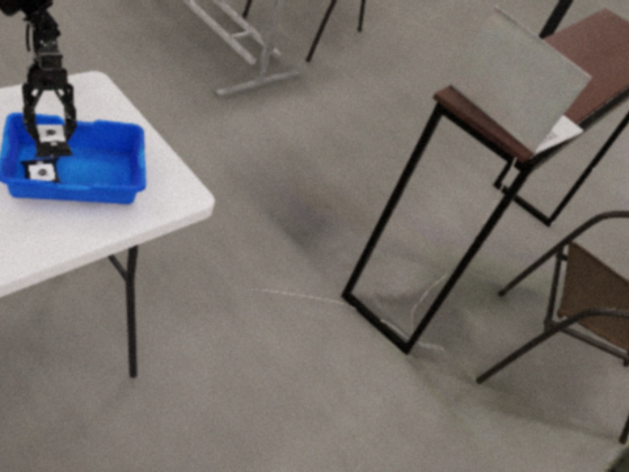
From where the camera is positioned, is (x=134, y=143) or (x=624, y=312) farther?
(x=624, y=312)

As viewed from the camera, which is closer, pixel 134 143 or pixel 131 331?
pixel 134 143

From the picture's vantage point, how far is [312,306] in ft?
8.344

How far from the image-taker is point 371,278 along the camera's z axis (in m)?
2.720

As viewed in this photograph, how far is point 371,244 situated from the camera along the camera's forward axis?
2389 mm

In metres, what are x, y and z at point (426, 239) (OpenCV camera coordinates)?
(0.483, 0.014, 2.967)

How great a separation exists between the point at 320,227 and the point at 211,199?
1.171 m

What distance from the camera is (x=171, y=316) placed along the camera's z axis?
234.1 cm

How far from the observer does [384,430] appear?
89.26 inches

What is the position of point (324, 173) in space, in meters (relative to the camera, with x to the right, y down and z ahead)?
(0.044, -0.280, 3.082)

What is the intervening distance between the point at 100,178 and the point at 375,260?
1404 mm

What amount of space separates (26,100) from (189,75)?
1.917 meters

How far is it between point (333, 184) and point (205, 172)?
57.5 cm

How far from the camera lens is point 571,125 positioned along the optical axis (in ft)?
6.563

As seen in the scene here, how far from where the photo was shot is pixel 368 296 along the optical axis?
2650 mm

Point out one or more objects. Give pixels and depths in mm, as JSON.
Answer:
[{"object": "light grey panel", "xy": [531, 108], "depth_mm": 1832}, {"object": "brown chair", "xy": [617, 312], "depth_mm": 2071}, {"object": "black packet", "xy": [51, 139], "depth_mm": 1491}, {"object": "high desk", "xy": [607, 54], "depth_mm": 2441}]

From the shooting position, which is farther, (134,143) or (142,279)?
(142,279)

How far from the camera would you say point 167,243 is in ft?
8.393
